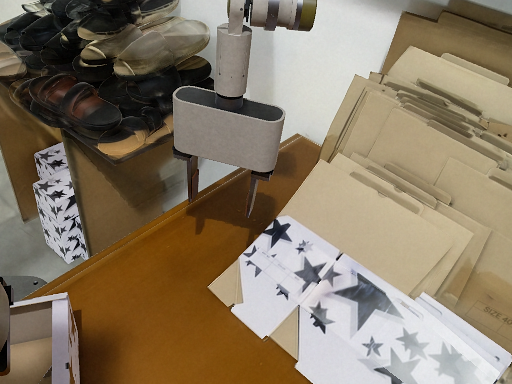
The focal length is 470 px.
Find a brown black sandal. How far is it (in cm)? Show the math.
Location: (58, 99)
Edge pixels: (67, 117), (85, 82)
Apparent size = √((85 - 67)² + (117 - 82)²) = 39 px
Physical size ≈ 9.5 cm
Depth = focal length · physical size / apparent size = 470 · 9.5 / 39 = 114.5 cm
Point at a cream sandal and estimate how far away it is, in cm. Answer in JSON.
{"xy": [190, 36], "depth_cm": 126.5}
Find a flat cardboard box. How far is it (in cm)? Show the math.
Location: (300, 284)
Edge pixels: (310, 380), (441, 231)
Apparent size = √((441 - 310)² + (380 - 231)²) = 198 px
Physical size ≈ 31.3 cm
Depth = focal length · physical size / apparent size = 470 · 31.3 / 198 = 74.3 cm
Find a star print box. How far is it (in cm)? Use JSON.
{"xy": [62, 232], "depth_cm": 168.0}
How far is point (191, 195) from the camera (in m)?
0.732
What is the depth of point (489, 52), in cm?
85.3
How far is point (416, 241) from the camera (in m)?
0.770
